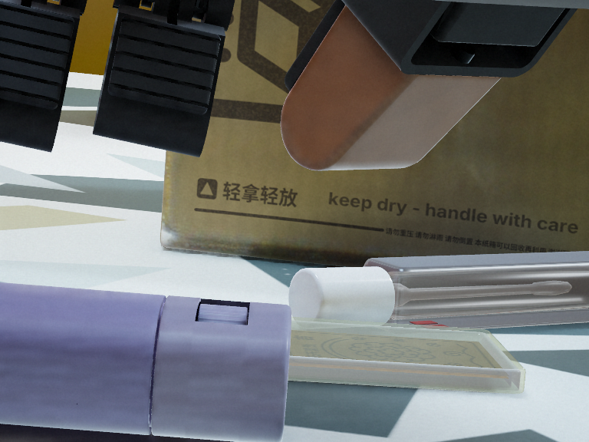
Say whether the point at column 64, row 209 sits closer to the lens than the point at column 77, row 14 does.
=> No.
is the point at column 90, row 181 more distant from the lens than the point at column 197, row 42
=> Yes.
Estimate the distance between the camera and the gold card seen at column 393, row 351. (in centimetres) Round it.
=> 41 centimetres.
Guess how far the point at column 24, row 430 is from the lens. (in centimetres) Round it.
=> 34 centimetres.
